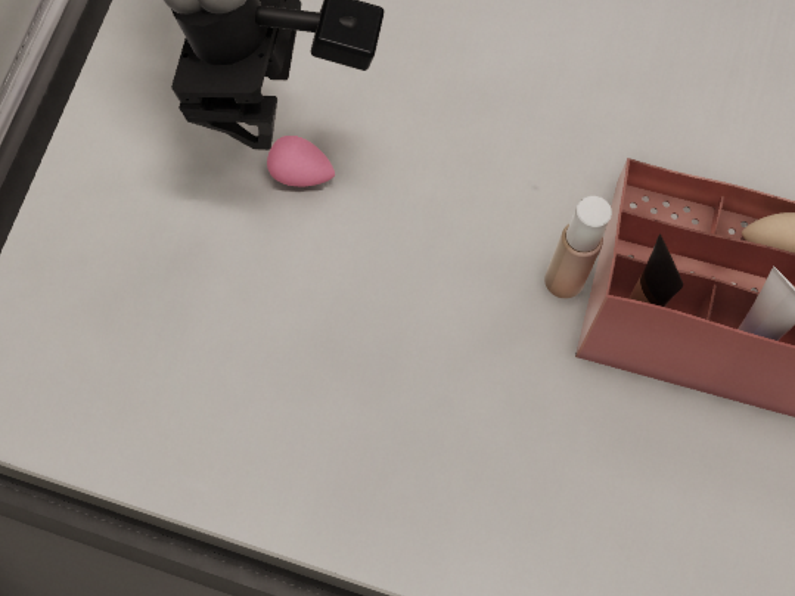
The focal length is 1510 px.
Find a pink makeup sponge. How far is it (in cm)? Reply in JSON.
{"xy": [283, 167], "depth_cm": 118.6}
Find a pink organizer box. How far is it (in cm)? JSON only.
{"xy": [696, 332], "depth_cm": 106.1}
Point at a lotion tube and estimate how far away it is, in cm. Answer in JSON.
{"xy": [780, 303], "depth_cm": 103.4}
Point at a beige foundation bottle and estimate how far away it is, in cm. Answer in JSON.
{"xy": [570, 270], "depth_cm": 112.7}
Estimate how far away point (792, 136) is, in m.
1.230
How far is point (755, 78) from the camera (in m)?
1.253
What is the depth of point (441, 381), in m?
1.147
